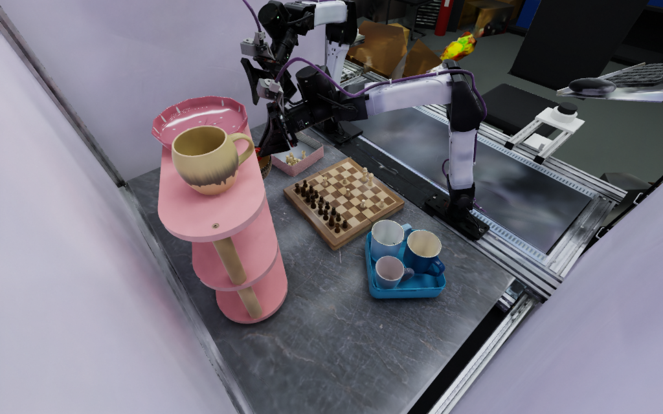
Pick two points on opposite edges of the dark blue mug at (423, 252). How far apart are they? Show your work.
Real size ≈ 11.6 cm
Opposite edges: (422, 274), (426, 231)
Apparent size = √((426 − 422)² + (274 − 231)²) = 43 px
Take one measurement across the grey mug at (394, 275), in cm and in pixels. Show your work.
Real size ≈ 7.4 cm
Opposite edges: (394, 257), (394, 287)
Apparent size = 287 − 257 = 30 px
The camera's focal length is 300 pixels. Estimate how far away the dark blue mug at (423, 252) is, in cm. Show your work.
Distance = focal length × real size ÷ apparent size = 300 × 11.6 ÷ 43 = 80.9 cm
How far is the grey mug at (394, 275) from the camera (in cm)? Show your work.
Distance = focal length × real size ÷ apparent size = 300 × 7.4 ÷ 30 = 74.0 cm
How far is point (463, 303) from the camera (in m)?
0.767
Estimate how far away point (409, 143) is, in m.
1.214
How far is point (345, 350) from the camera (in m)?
0.693
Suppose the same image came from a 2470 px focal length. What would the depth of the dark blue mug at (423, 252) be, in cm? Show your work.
Distance = focal length × real size ÷ apparent size = 2470 × 11.6 ÷ 43 = 666.3 cm
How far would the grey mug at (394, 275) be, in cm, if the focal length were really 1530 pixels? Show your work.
Distance = focal length × real size ÷ apparent size = 1530 × 7.4 ÷ 30 = 377.4 cm
